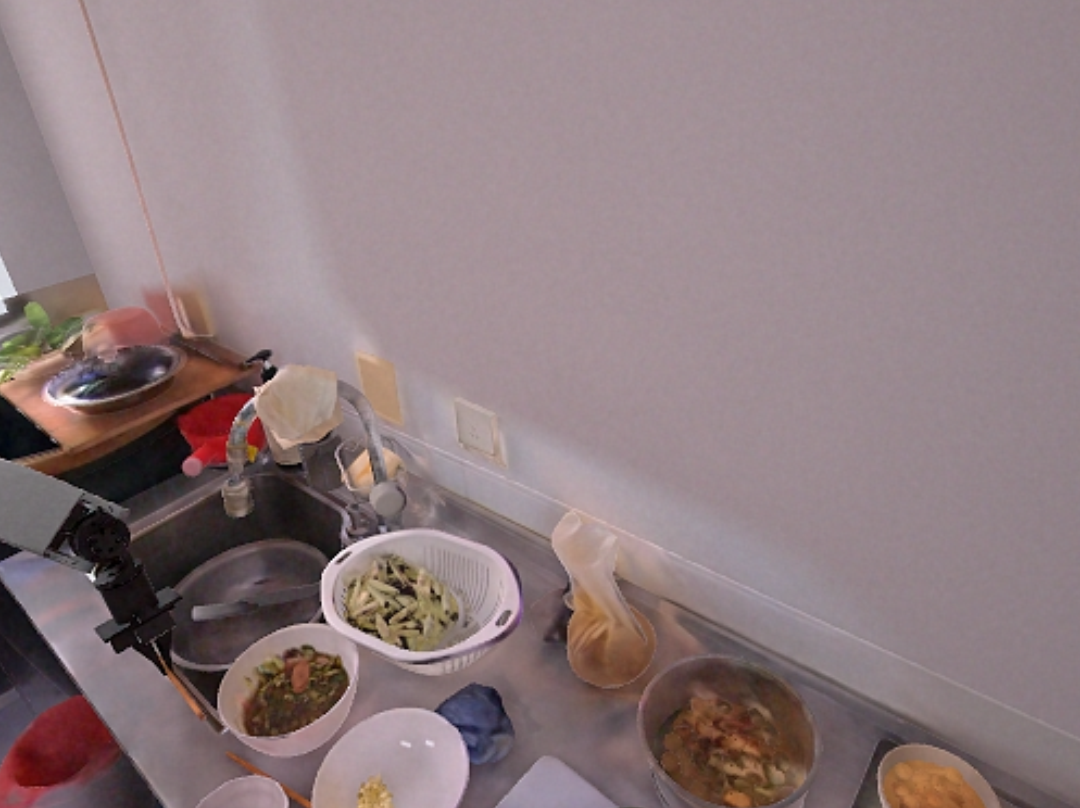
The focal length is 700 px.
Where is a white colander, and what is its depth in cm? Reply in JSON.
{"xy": [457, 615], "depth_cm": 106.1}
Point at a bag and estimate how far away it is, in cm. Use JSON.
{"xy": [629, 648], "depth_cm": 92.5}
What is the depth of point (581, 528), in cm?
98.5
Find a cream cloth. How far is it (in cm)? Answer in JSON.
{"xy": [287, 396], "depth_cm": 100.6}
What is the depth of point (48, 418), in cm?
147.1
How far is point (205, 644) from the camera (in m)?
1.336
